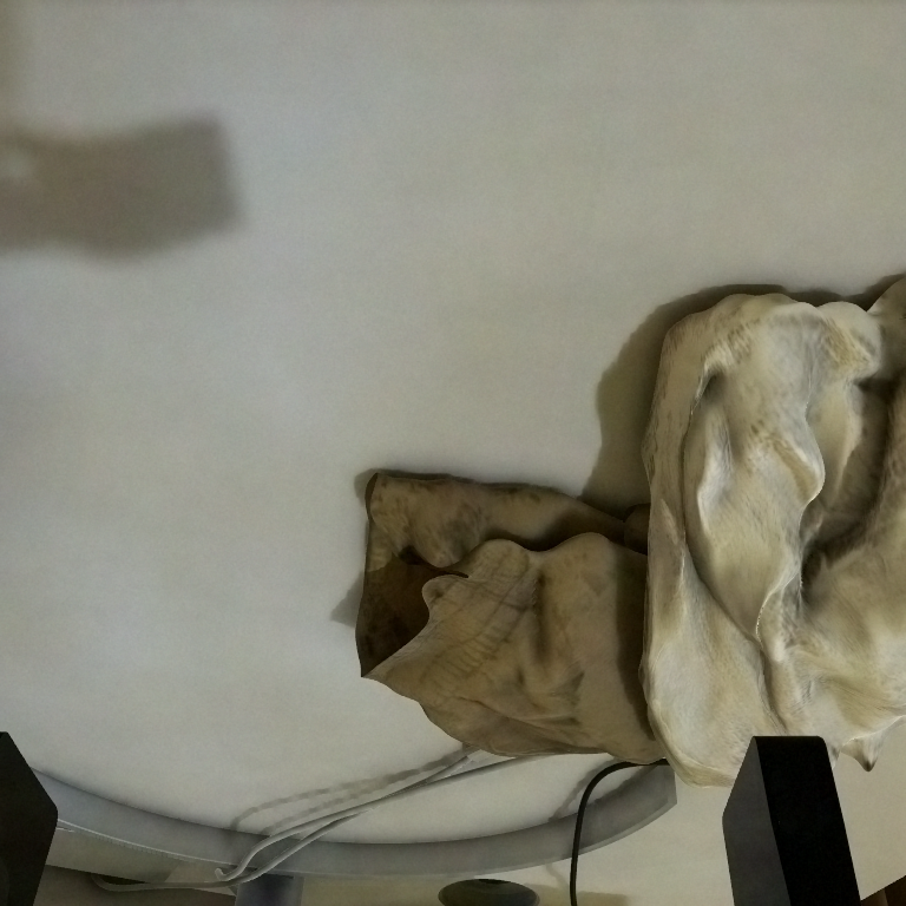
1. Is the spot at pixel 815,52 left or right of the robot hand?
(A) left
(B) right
B
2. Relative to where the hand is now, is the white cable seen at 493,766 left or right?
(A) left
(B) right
B
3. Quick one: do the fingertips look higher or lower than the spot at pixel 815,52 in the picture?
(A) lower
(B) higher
A
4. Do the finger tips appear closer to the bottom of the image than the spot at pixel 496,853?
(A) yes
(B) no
B
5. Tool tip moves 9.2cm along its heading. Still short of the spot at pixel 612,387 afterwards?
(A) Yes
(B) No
A
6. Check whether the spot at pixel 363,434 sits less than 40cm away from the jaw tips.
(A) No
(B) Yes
B
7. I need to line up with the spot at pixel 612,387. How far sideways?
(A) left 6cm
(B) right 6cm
B
